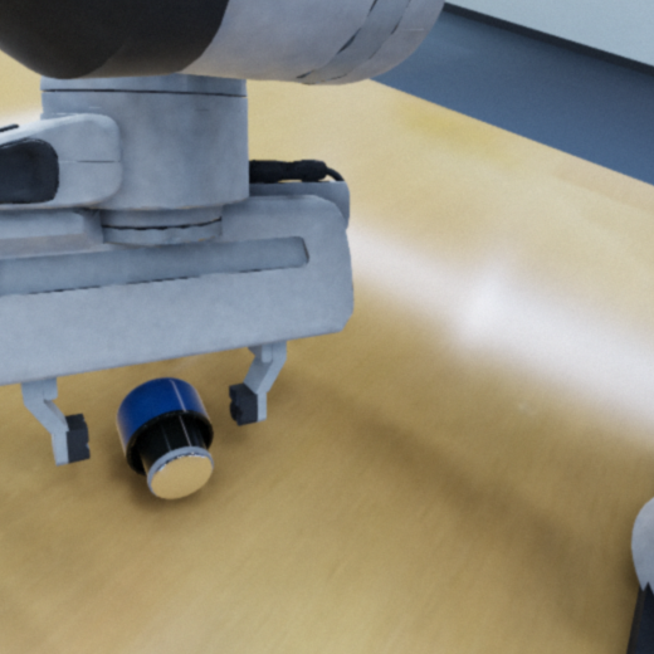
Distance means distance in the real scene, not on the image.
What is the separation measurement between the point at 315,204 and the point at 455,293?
0.804 feet

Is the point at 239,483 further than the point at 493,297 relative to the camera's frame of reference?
No

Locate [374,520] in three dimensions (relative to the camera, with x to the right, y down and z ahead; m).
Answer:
(0.025, 0.099, 0.350)

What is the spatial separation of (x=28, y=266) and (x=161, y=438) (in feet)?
0.328

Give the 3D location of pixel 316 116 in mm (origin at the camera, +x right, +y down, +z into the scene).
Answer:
(-14, -269, 826)

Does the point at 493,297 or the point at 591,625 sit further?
the point at 493,297

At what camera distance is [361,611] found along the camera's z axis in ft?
1.014

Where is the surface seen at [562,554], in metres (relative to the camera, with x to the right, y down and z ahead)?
(0.124, 0.119, 0.353)

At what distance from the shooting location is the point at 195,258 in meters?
0.309

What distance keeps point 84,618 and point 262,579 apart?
7.5 centimetres

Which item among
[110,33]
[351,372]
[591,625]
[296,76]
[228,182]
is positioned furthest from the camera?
[351,372]

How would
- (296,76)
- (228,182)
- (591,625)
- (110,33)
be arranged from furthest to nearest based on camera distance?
1. (591,625)
2. (228,182)
3. (296,76)
4. (110,33)

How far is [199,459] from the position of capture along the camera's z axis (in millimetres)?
319

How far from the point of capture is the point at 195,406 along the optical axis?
33.5 cm

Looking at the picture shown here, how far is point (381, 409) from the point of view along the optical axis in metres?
0.416

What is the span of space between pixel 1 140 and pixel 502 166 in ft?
2.192

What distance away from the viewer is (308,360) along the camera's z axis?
17.37 inches

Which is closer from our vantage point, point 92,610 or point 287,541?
point 92,610

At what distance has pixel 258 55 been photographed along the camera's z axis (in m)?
0.191

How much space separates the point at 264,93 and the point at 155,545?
679 millimetres

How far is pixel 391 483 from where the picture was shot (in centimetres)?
37.1

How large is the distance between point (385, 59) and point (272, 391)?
230 mm

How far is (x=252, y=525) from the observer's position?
33.5cm
